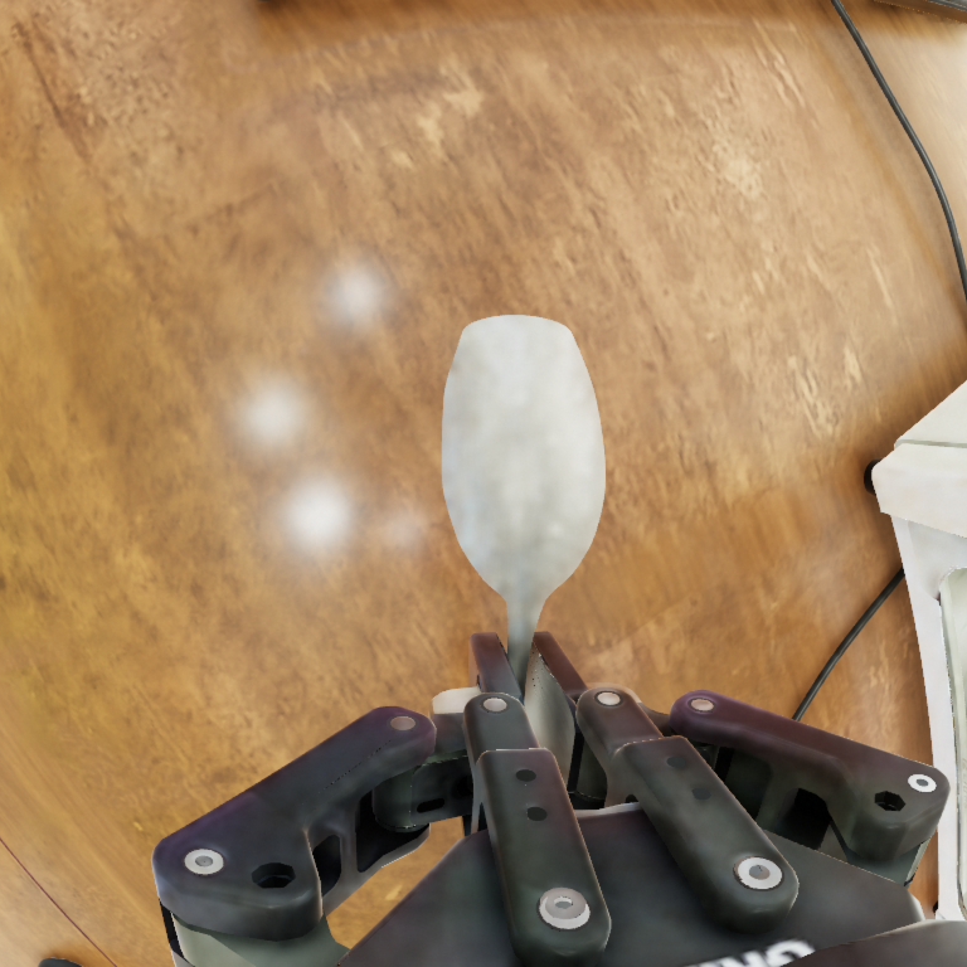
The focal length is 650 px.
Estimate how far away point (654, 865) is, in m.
0.073
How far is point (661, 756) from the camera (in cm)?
8.9
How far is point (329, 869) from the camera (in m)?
0.095
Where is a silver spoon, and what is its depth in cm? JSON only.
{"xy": [504, 485], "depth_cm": 13.4}
